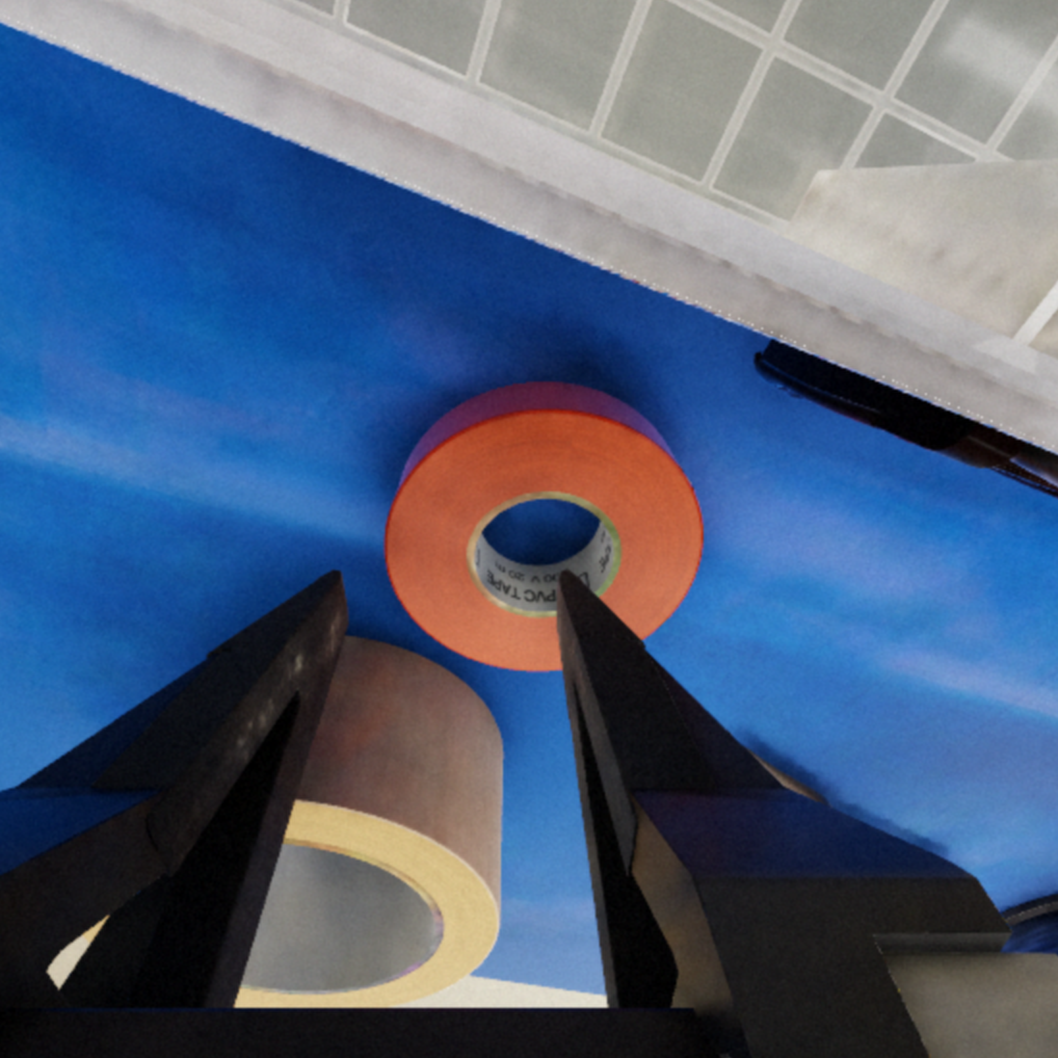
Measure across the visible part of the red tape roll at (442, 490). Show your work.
True size ≈ 7.1 cm
Edge pixels: (391, 581), (683, 470)
Size in the image = √((683 - 391)² + (581 - 470)²) = 312 px
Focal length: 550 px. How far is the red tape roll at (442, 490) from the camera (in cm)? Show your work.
Distance from the camera = focal length × true size / size in the image = 550 × 7.1 / 312 = 12.5 cm
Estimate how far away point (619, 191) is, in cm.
3.8
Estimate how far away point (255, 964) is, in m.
0.163
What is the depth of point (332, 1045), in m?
0.044
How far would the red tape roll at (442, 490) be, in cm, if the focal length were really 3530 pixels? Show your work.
Distance from the camera = focal length × true size / size in the image = 3530 × 7.1 / 312 = 80.3 cm
